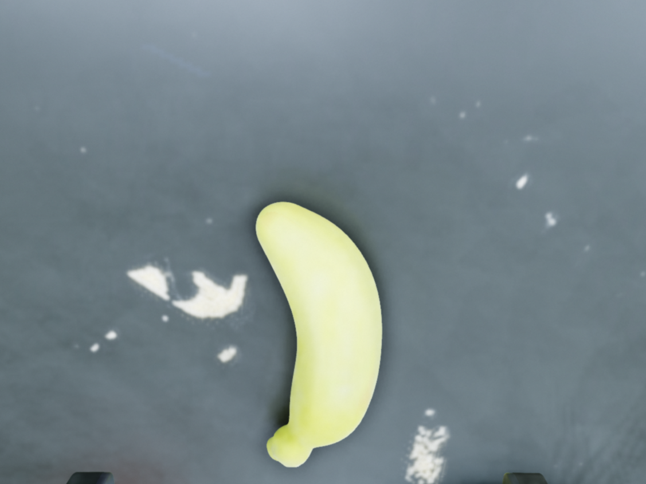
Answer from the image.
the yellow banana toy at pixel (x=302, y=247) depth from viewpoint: 14.6 cm
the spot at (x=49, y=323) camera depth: 17.7 cm
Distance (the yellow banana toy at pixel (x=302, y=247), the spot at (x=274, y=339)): 4.9 cm
